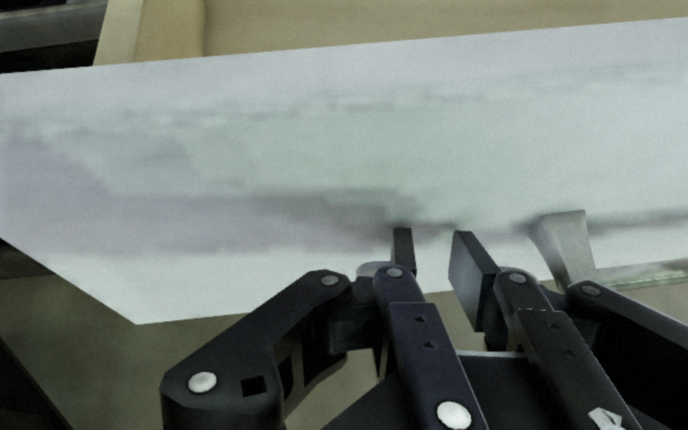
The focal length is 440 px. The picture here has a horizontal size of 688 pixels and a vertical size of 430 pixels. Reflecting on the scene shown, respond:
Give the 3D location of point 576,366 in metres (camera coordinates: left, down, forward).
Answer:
(-0.045, 0.029, 0.085)

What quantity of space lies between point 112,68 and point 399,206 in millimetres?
96

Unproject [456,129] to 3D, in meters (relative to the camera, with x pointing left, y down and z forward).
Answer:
(-0.031, -0.024, 0.121)

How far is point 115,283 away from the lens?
0.186m

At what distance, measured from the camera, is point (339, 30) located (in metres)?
0.273

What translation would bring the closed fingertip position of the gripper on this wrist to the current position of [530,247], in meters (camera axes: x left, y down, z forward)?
(-0.052, 0.001, 0.029)

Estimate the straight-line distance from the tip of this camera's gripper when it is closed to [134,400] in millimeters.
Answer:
907

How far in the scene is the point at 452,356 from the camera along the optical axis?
8.6cm

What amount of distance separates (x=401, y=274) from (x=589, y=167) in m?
0.076

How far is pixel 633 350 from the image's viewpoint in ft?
0.381

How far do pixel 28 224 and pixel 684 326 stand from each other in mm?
186

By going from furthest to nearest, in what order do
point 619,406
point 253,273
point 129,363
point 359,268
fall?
point 129,363
point 253,273
point 359,268
point 619,406

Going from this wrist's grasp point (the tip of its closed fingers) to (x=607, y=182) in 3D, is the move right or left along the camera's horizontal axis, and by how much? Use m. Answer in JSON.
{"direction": "right", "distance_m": 0.060}

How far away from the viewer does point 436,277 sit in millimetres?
223

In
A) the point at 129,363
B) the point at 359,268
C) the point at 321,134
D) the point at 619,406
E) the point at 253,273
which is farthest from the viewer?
the point at 129,363

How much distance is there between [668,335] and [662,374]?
0.010 m

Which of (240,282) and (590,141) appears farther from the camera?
(240,282)

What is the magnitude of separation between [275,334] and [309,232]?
70 millimetres

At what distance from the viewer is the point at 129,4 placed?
0.174m

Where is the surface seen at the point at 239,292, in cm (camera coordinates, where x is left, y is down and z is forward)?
(5.0, 3.7, 21.2)

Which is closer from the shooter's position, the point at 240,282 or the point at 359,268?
the point at 359,268

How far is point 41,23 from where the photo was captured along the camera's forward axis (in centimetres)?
36.5

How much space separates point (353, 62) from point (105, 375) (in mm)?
997

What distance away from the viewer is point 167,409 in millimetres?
82

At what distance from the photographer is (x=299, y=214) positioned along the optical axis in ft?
0.500

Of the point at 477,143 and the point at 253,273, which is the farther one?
the point at 253,273

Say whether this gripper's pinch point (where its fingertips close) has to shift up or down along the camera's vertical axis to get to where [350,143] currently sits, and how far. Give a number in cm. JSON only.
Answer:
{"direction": "up", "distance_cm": 3.4}
